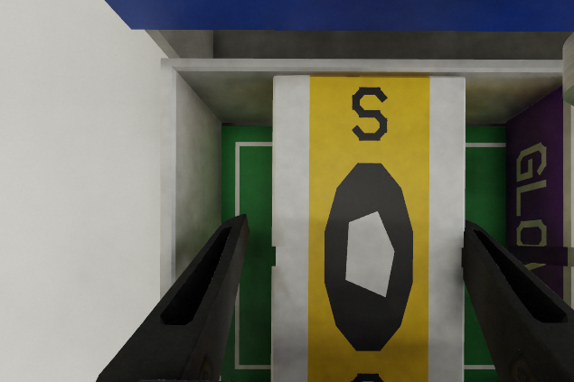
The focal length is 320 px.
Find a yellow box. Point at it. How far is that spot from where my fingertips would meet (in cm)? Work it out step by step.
Where the fingertips would meet: at (352, 228), depth ~ 12.4 cm
Yellow box: at (352, 204), depth ~ 11.3 cm
Ahead = object depth - fingertip depth = 11.3 - 12.4 = -1.1 cm
Right of the fingertips ~ -0.1 cm
Down from the fingertips ~ -0.8 cm
Distance = sqrt(ahead**2 + right**2 + down**2) = sqrt((-1.1)**2 + (-0.1)**2 + (-0.8)**2) = 1.4 cm
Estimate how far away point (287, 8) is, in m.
0.09
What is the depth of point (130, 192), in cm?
17.6
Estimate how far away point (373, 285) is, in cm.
11.3
